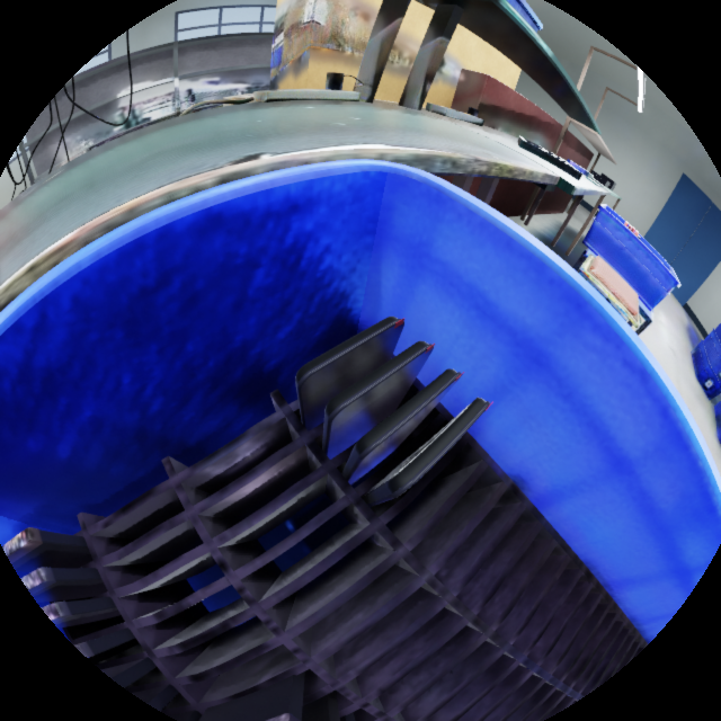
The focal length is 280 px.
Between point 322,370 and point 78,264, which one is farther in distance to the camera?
point 322,370

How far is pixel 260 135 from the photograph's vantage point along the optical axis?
0.584ft

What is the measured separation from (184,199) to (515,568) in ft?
1.002

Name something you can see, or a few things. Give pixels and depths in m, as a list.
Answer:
- black rectangular panel [439, 442]: 0.123 m

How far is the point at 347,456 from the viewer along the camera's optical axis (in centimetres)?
16.5

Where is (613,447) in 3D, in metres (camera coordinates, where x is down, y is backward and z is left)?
(0.049, -0.105, -0.142)

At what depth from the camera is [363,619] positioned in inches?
4.39

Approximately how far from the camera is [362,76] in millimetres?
482

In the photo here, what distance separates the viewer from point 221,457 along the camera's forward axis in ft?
0.497

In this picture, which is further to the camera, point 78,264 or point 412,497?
point 412,497

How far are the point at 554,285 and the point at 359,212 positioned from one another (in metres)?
0.117

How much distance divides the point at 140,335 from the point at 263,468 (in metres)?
0.103

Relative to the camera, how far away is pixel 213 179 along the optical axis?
0.119 m

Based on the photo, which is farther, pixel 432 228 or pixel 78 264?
pixel 432 228

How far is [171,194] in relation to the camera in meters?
0.109

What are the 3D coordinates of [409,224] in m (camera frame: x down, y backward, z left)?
(-0.084, -0.157, -0.030)

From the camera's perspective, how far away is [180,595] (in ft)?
0.478

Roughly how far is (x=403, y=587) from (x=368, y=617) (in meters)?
0.028
